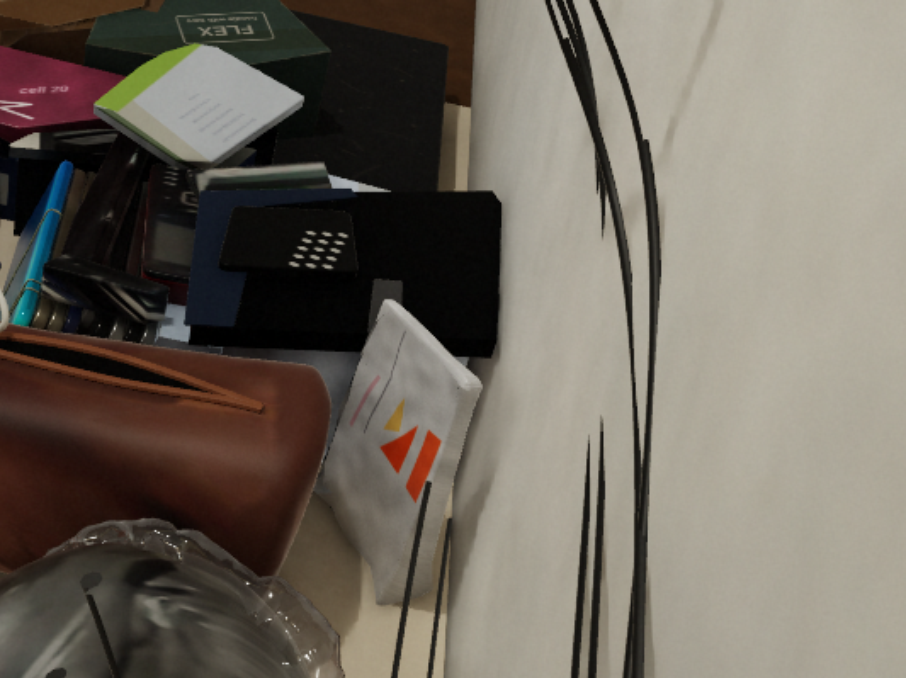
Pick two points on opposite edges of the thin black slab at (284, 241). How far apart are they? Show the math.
Actual span ≈ 7.8 cm
Opposite edges: (224, 238), (355, 245)
Span in the image = sqrt((355 - 224)^2 + (245 - 238)^2) = 131 px
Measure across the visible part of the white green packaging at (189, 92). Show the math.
Actual span ≈ 8.2 cm
Opposite edges: (163, 53), (232, 154)
Span in the image = sqrt((232 - 163)^2 + (154 - 53)^2) = 122 px
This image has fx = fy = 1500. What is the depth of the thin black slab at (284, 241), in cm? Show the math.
Distance = focal length * actual span / span in the image = 1500 * 7.8 / 131 = 89.3 cm
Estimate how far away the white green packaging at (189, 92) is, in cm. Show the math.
Distance = focal length * actual span / span in the image = 1500 * 8.2 / 122 = 100.8 cm
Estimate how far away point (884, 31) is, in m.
0.359
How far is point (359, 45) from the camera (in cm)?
122.9
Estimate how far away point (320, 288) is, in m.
0.863
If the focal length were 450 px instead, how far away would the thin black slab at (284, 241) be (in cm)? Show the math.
Distance = focal length * actual span / span in the image = 450 * 7.8 / 131 = 26.8 cm
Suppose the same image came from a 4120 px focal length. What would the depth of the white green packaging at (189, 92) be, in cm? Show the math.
Distance = focal length * actual span / span in the image = 4120 * 8.2 / 122 = 276.9 cm
